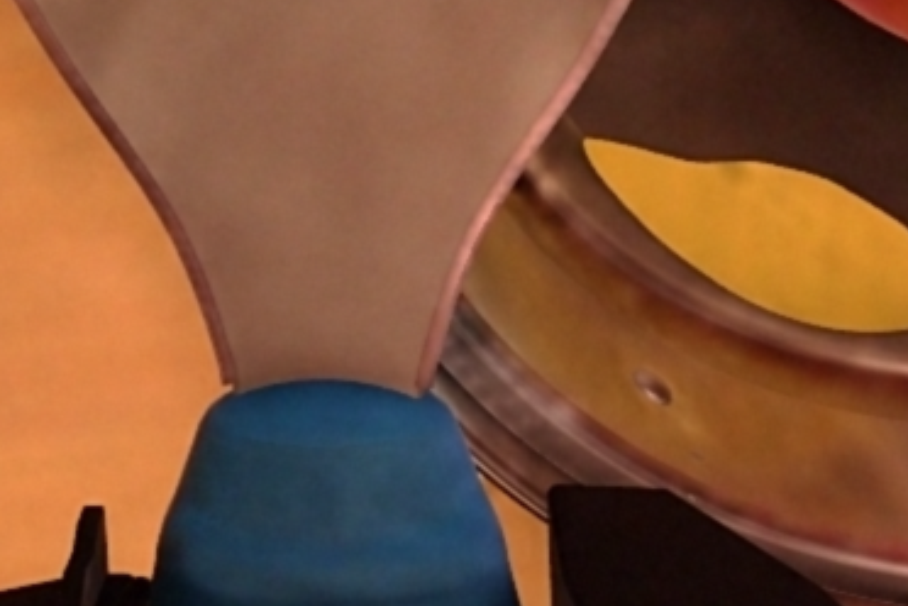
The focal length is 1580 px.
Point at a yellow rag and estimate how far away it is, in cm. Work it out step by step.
Position in the image: (828, 245)
Edges: (740, 295), (783, 166)
Size in the image = √((783 − 740)² + (295 − 166)²) = 136 px
Physical size ≈ 1.0 cm
Distance from the camera = focal length × physical size ÷ size in the image = 1580 × 1.0 ÷ 136 = 11.6 cm
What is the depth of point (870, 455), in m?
0.112
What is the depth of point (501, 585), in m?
0.071
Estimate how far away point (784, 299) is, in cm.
11.9
